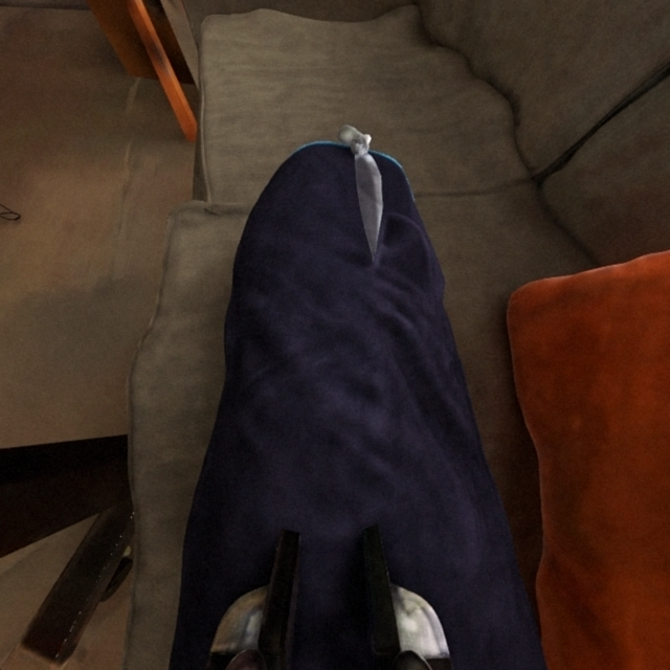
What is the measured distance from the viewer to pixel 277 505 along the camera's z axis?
8.5cm

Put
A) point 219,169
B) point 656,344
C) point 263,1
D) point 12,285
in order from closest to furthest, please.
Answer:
point 656,344 → point 219,169 → point 263,1 → point 12,285

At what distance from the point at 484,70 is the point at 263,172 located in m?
0.435

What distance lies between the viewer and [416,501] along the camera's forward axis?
87mm

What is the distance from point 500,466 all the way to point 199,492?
0.285 m

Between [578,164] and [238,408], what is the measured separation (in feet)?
1.611

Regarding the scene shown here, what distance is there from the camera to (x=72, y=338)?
739 millimetres

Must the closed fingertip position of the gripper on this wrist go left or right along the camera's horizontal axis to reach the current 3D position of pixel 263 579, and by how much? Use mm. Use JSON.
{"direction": "left", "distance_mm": 23}

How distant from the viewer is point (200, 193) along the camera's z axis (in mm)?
382

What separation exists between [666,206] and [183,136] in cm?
163.4

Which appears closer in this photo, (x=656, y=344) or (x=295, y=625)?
(x=295, y=625)

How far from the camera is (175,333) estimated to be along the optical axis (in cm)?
25.4

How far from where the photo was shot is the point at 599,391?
0.156 m

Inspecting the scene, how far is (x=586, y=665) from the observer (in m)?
0.147

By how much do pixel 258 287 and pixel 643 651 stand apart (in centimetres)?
30.6

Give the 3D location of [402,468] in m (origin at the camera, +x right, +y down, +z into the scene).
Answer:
(0.028, 0.056, 0.091)

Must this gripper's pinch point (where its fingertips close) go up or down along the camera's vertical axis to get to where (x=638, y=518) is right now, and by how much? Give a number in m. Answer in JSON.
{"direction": "down", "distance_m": 0.030}

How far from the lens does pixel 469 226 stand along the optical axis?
1.084 ft

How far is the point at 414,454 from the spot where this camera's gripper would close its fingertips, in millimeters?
44

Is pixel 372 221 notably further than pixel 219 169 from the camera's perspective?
No

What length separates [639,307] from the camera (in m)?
0.148

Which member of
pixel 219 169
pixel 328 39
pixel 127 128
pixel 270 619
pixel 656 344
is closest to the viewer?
pixel 270 619

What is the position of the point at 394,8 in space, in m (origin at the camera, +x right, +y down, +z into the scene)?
(0.143, -0.787, 0.526)

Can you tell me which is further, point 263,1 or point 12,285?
point 12,285

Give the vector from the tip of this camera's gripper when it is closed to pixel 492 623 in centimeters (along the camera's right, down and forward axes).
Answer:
(5.9, 2.8, -1.3)

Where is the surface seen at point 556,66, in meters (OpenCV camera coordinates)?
(0.301, -0.365, 0.296)

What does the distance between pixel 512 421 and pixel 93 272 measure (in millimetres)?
1290
